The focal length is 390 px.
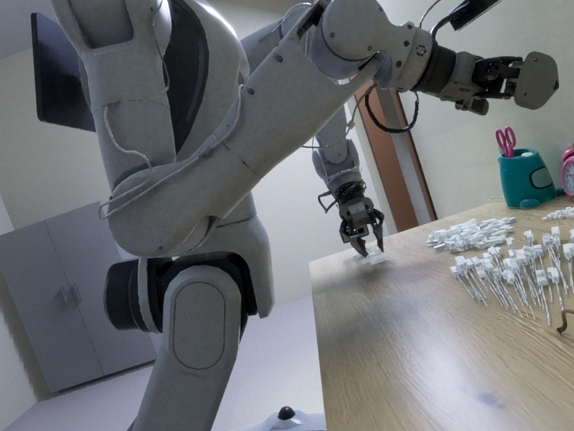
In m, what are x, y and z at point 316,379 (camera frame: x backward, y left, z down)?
(-1.918, -0.145, 0.810)

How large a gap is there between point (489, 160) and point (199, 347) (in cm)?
98.3

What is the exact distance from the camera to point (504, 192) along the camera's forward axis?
892 mm

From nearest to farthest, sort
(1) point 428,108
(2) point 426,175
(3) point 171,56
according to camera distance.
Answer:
(3) point 171,56 < (1) point 428,108 < (2) point 426,175

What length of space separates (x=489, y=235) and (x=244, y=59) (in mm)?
552

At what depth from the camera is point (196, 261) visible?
28.13 inches

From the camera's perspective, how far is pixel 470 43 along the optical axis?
1060mm

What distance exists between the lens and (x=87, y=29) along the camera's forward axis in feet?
1.58

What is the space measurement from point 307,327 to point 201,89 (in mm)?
2245

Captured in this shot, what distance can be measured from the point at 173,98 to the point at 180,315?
37.0 centimetres

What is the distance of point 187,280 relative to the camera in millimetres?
680

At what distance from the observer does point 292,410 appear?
102.8 cm

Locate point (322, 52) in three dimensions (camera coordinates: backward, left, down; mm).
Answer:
(-465, -42, -194)

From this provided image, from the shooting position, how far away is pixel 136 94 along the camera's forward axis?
18.27 inches

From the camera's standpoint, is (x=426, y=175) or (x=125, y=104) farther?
(x=426, y=175)

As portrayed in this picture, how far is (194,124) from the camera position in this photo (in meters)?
0.66

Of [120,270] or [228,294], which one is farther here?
[120,270]
